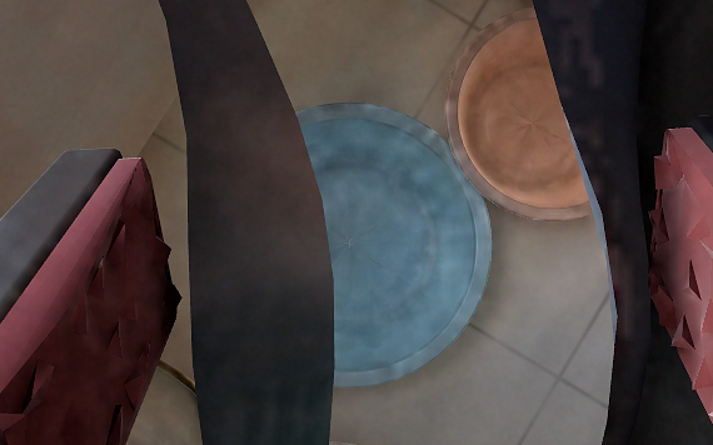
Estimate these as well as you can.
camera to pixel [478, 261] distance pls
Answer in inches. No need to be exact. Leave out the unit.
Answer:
35
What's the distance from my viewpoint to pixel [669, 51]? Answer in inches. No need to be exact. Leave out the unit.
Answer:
4
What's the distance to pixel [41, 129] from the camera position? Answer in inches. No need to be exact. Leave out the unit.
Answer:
27
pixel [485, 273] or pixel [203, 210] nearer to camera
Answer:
pixel [203, 210]
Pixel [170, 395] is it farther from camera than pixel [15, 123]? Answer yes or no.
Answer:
Yes.
